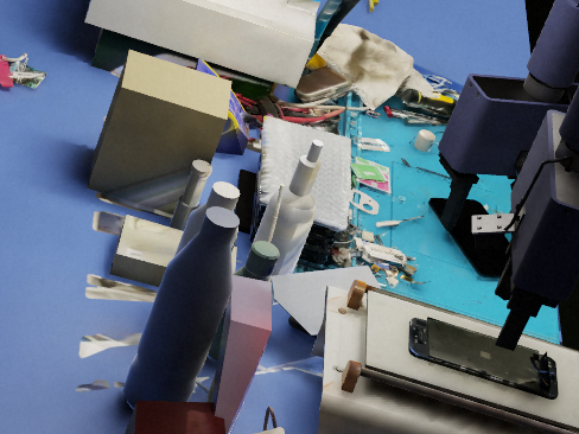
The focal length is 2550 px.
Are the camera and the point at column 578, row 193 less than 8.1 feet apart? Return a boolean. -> True
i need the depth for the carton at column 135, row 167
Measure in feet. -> 7.7 feet.
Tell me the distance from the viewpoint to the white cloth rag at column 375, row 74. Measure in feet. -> 8.7 feet.
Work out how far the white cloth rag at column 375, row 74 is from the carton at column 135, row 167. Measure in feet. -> 1.3 feet.
